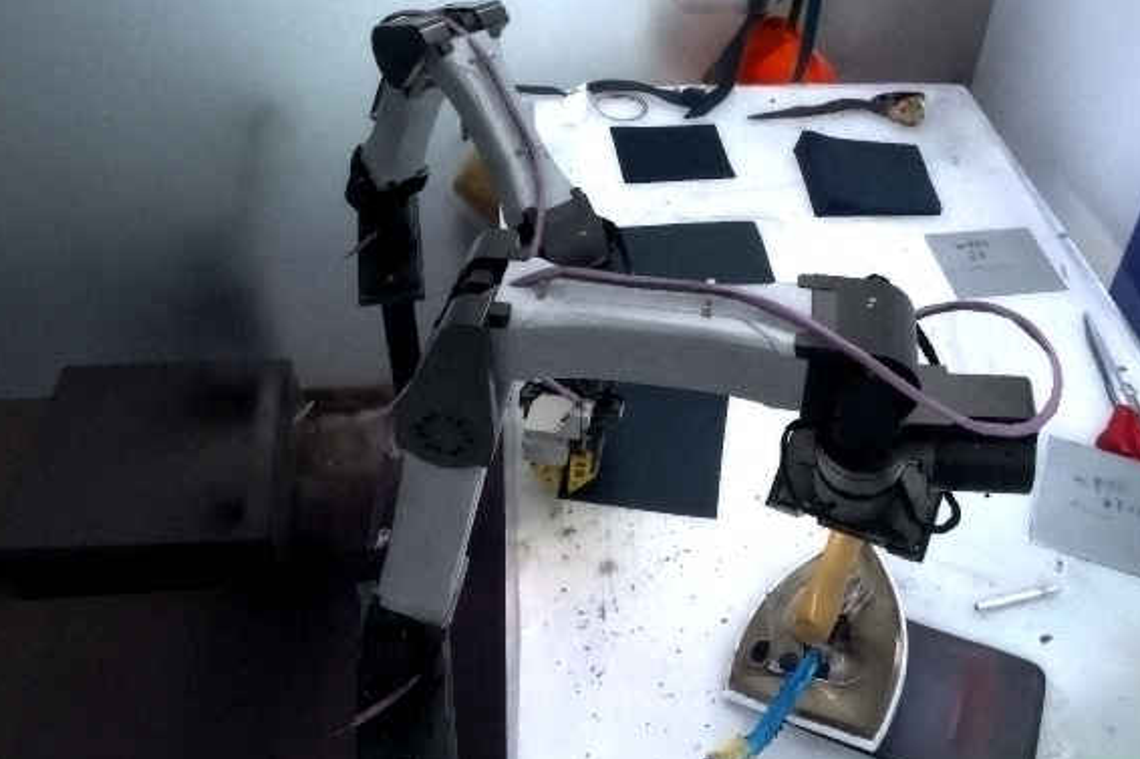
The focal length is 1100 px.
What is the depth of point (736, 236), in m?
1.437
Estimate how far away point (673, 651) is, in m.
0.977
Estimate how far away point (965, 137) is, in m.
1.649
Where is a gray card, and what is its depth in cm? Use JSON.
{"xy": [1014, 254], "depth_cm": 143.1}
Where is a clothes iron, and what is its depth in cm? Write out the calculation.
Pixel: (836, 649)
Edge pixels: (737, 641), (900, 695)
Size in the image = sqrt((900 - 737)**2 + (695 - 641)**2) = 172 px
Actual size ~ 14.2 cm
Distance = focal length * actual size / size in the image = 1100 * 14.2 / 172 = 90.8 cm
